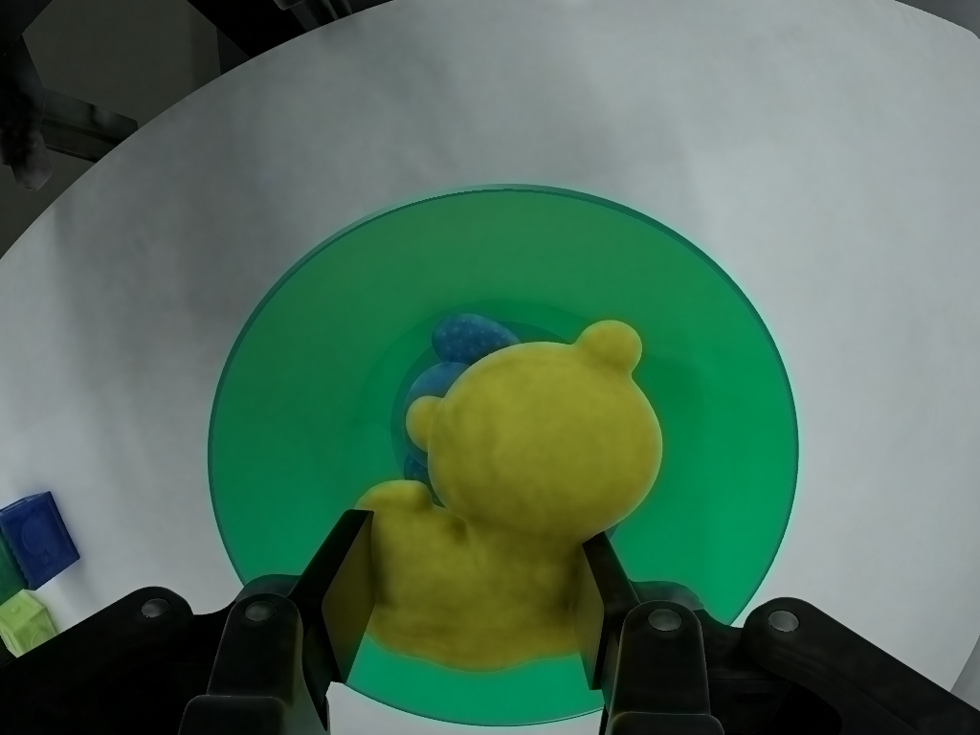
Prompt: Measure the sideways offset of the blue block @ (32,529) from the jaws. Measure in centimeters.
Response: 30.1 cm to the left, approximately.

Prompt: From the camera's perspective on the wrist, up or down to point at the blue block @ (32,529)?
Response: Move down in the image.

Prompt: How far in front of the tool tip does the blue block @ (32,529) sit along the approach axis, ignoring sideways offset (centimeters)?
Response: Still 4.7 cm.

